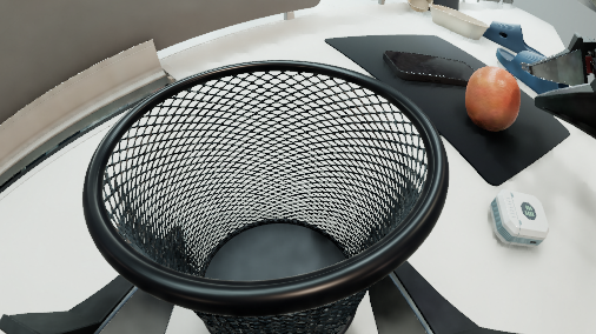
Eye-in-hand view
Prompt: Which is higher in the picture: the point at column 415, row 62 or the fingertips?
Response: In the picture, the point at column 415, row 62 appears higher than the fingertips.

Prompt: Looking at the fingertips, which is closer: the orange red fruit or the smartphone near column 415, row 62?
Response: The closer one is the orange red fruit.

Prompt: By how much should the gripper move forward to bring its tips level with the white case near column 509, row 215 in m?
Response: Approximately 0.035m.

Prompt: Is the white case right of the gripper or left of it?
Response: Right!

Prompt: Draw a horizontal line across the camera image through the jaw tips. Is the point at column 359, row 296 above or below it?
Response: In the camera image, the point at column 359, row 296 is below the jaw tips.

